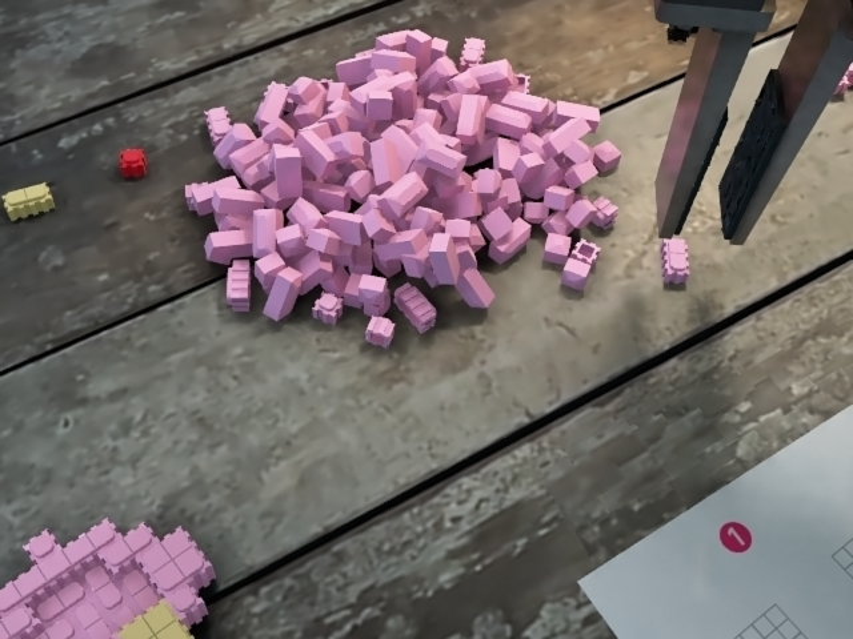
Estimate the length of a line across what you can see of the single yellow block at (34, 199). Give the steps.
Actual span ≈ 1.6 cm
Edge pixels: (5, 208), (51, 195)
Span in the image = √((51 - 5)² + (208 - 195)²) = 48 px
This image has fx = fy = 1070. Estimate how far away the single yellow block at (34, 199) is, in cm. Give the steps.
Depth = focal length · actual span / span in the image = 1070 · 1.6 / 48 = 35.7 cm
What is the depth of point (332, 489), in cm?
31.6
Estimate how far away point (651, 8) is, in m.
0.438
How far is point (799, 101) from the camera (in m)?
0.281
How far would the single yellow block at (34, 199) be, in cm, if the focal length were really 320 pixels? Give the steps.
Depth = focal length · actual span / span in the image = 320 · 1.6 / 48 = 10.7 cm
